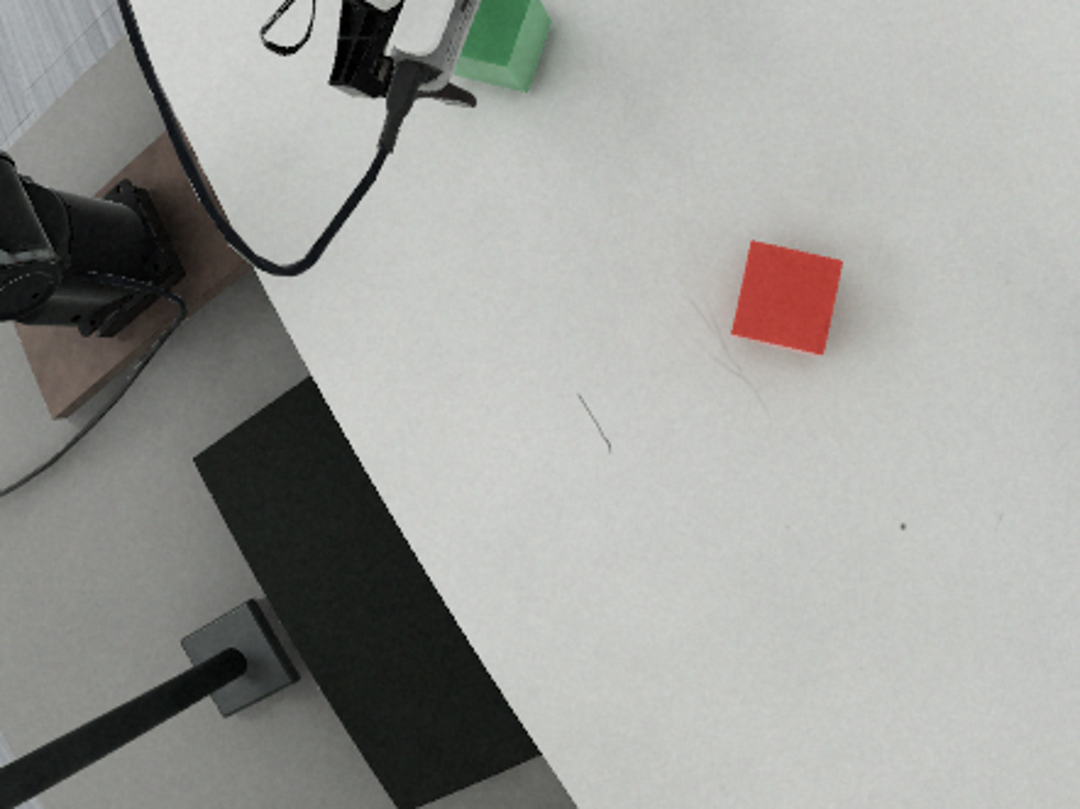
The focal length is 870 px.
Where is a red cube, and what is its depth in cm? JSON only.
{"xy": [783, 318], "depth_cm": 43.1}
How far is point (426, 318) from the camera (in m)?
0.527
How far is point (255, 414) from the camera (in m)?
0.594
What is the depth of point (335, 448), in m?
0.579
